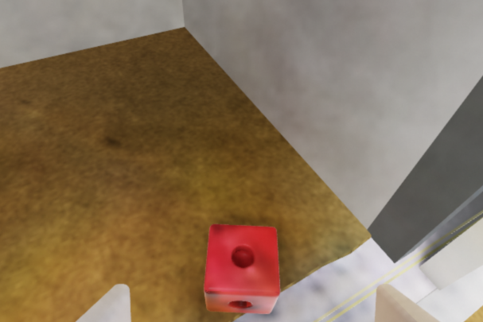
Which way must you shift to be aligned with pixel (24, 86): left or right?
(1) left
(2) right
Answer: 1
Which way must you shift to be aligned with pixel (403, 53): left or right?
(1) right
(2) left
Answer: 1
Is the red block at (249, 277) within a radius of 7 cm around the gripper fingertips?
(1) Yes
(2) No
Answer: 1
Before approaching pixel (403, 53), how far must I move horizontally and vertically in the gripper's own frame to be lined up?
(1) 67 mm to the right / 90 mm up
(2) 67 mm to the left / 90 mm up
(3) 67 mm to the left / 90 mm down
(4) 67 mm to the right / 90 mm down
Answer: 1
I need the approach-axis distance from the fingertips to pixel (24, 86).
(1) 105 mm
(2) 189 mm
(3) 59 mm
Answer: 2
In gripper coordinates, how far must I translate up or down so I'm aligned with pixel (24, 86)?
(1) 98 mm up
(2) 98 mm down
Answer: 1
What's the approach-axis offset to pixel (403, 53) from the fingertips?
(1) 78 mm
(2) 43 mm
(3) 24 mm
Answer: 2
